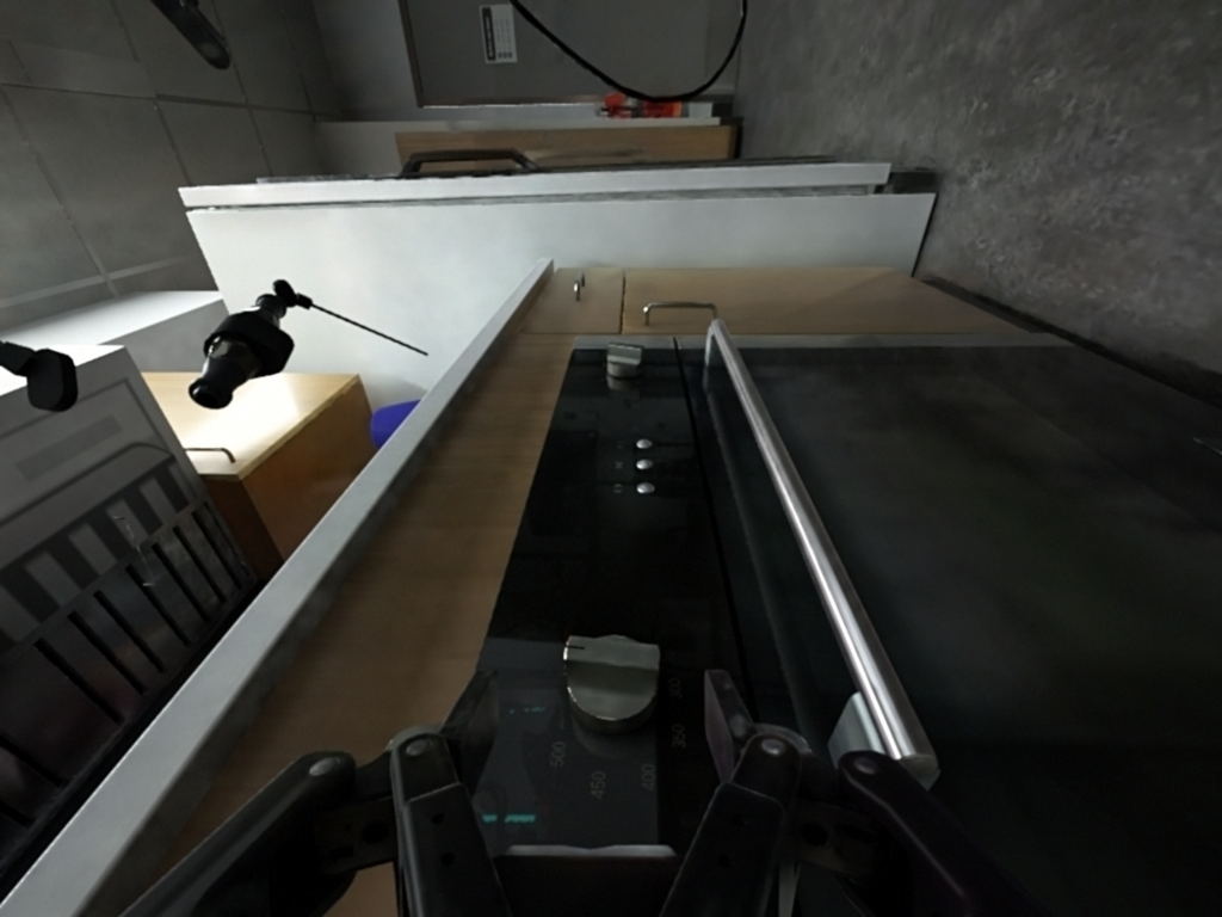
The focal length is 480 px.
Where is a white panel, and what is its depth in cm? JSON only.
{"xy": [755, 186], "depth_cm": 105.0}
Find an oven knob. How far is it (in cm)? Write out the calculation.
Location: (603, 682)
Endpoints: (568, 685), (658, 685)
Apparent size = 658 - 568 = 90 px
True size ~ 3.7 cm
Depth = focal length * true size / apparent size = 480 * 3.7 / 90 = 19.7 cm
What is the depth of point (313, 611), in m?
0.271
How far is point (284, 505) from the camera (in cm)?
97.8
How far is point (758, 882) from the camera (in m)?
0.071
